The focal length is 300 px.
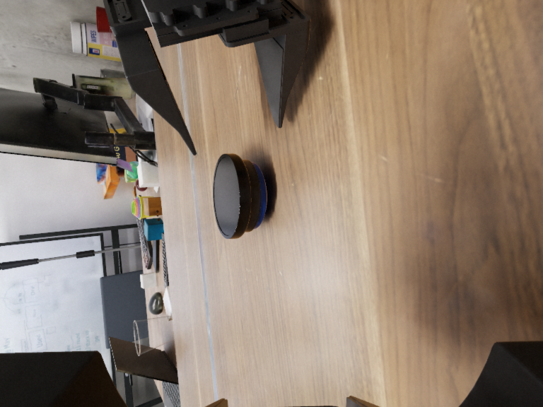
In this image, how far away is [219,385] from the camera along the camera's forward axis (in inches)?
18.97

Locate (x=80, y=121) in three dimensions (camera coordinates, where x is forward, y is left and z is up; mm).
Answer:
(1045, 673, 290)

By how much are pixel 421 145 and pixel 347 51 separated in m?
0.090

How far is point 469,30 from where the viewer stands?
0.146 metres

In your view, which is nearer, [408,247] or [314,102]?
[408,247]

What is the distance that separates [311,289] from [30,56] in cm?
161.7

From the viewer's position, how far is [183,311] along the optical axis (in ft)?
2.089

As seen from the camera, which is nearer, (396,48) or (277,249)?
(396,48)

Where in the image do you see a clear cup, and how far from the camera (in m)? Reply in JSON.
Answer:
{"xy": [150, 329], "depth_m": 0.782}

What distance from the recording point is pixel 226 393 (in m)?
0.458

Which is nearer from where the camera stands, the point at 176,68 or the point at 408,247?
the point at 408,247

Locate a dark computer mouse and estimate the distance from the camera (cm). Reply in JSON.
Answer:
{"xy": [155, 299], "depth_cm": 105.3}

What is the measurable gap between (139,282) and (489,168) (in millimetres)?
2017

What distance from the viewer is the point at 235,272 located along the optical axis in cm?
39.9

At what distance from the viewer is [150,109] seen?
0.797m

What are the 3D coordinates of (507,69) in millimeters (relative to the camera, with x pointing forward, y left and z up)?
(134, -107, 61)

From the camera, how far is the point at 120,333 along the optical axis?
1776 mm

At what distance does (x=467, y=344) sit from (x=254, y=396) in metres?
0.304

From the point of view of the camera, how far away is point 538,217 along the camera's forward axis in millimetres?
129
